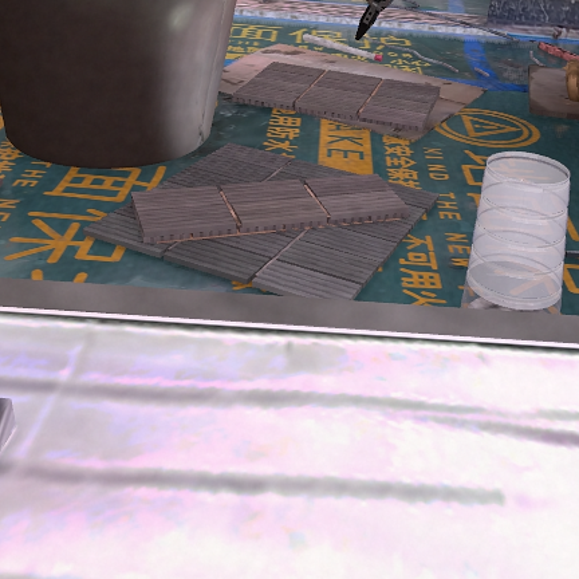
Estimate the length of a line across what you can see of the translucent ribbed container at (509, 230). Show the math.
Real size: about 7.6 cm
Edge pixels: (474, 228), (565, 235)
Size in the image = sqrt((565 - 474)^2 + (235 - 228)^2) = 91 px
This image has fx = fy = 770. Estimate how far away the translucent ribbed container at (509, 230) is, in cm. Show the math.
Distance = focal length * real size / size in the image = 770 * 7.6 / 91 = 64.3 cm
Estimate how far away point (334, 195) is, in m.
0.884
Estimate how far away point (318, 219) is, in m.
0.834
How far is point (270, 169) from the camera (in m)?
0.962
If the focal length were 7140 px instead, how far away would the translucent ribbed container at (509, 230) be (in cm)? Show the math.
Distance = focal length * real size / size in the image = 7140 * 7.6 / 91 = 596.3 cm
